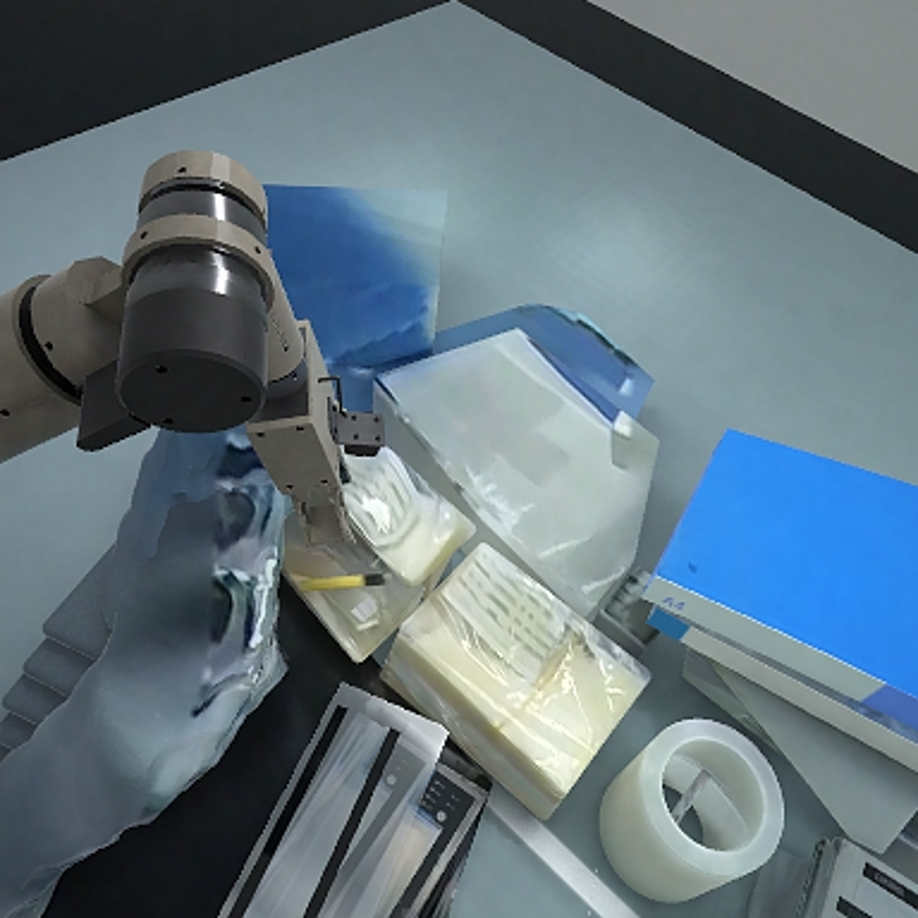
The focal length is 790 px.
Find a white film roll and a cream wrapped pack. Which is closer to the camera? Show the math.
White film roll: pixel (656, 857), depth ≈ 58.5 cm
Cream wrapped pack: pixel (543, 684), depth ≈ 64.5 cm
Comparison: 58.5 < 64.5
Answer: white film roll
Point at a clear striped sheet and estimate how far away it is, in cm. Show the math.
Position in the image: (352, 759)
Edge pixels: (279, 796), (398, 855)
Size in the image = √((398 − 279)² + (855 − 796)²) = 133 px
Actual size ≈ 10.8 cm
Distance from the camera = focal length × actual size ÷ size in the image = 790 × 10.8 ÷ 133 = 64.2 cm
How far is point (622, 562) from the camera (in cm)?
75.4
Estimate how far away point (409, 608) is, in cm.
72.7
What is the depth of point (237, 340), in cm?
31.1
